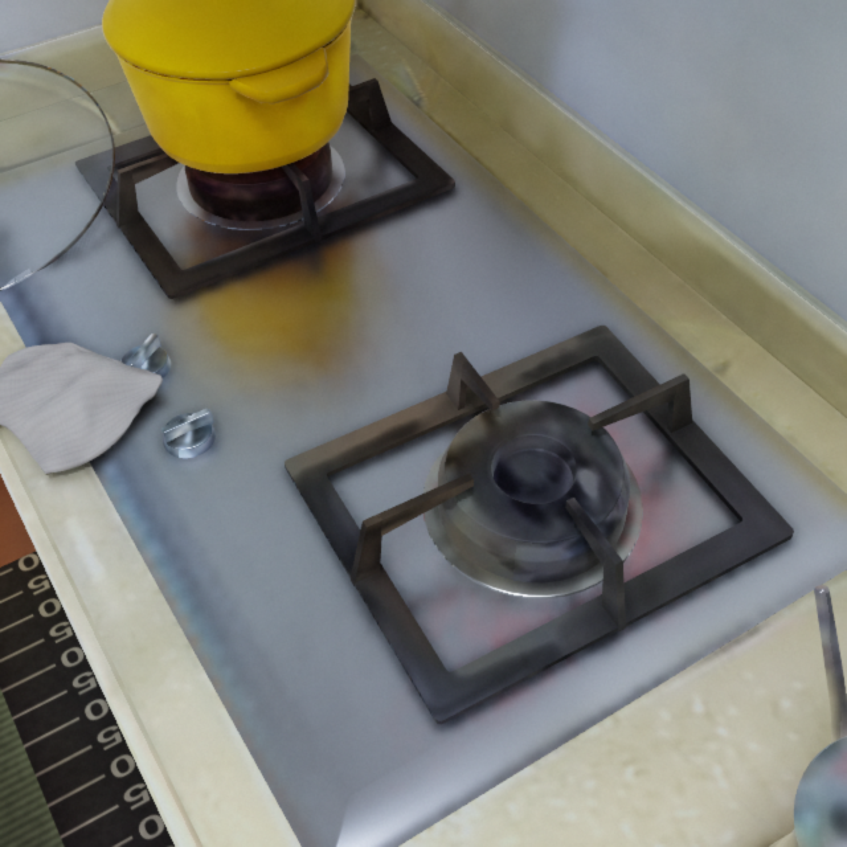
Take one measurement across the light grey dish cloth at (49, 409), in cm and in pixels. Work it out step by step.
Actual size: about 9.3 cm
Endpoints: (18, 438), (107, 357)
Size in pixels = sqrt((107 - 18)^2 + (438 - 357)^2) = 120 px
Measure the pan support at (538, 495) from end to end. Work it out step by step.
Actual size: about 27.9 cm
Endpoints: (362, 598), (690, 407)
Size in pixels = sqrt((690 - 362)^2 + (598 - 407)^2) = 380 px
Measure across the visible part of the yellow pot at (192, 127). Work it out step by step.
Actual size: about 17.6 cm
Endpoints: (143, 117), (347, 89)
Size in pixels = sqrt((347 - 143)^2 + (117 - 89)^2) = 206 px
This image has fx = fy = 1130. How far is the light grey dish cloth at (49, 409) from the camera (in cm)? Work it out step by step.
Distance = focal length * actual size / size in pixels = 1130 * 9.3 / 120 = 87.6 cm
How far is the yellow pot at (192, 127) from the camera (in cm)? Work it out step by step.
Distance = focal length * actual size / size in pixels = 1130 * 17.6 / 206 = 96.5 cm
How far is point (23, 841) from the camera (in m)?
1.489
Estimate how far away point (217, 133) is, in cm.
94.1
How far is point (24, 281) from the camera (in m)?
0.993
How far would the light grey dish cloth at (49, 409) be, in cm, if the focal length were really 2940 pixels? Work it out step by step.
Distance = focal length * actual size / size in pixels = 2940 * 9.3 / 120 = 227.9 cm
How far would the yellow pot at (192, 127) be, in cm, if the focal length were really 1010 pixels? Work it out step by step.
Distance = focal length * actual size / size in pixels = 1010 * 17.6 / 206 = 86.3 cm
